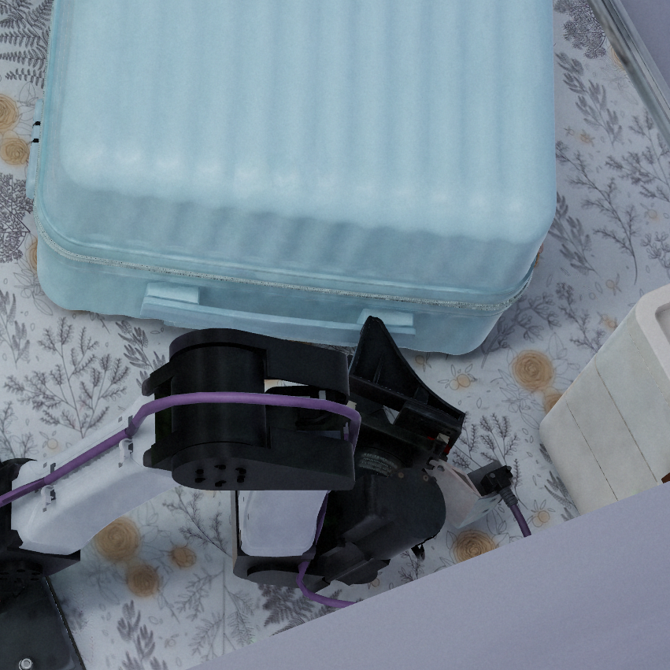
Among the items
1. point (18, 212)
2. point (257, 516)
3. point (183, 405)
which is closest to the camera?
point (183, 405)

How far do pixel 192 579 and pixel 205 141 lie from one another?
0.367 metres

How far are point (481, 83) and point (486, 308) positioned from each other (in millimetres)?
188

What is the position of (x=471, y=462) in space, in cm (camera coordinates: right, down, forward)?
(11.8, 11.0, 178.6)

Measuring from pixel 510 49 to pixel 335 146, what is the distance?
181 millimetres

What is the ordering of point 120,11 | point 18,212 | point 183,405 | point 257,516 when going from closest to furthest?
1. point 183,405
2. point 257,516
3. point 120,11
4. point 18,212

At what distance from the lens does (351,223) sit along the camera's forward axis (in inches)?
62.94

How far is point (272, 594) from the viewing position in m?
1.699

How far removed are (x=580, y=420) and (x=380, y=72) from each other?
340mm

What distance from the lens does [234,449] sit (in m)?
1.316

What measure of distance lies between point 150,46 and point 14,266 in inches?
10.77

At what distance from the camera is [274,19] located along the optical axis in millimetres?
1634

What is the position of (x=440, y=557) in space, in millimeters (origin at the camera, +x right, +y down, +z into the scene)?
(89, 188, 1743)

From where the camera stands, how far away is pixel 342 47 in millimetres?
1635

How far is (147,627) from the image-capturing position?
166.6 cm

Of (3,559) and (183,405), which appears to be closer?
(183,405)

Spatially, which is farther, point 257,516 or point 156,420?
point 257,516

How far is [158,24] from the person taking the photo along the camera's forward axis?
160.9 cm

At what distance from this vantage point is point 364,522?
1533 mm

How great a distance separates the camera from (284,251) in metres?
1.634

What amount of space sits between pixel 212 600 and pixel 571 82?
631 millimetres

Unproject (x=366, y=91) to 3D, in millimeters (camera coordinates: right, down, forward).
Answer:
(25, -191, 1625)

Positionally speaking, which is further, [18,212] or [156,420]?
[18,212]
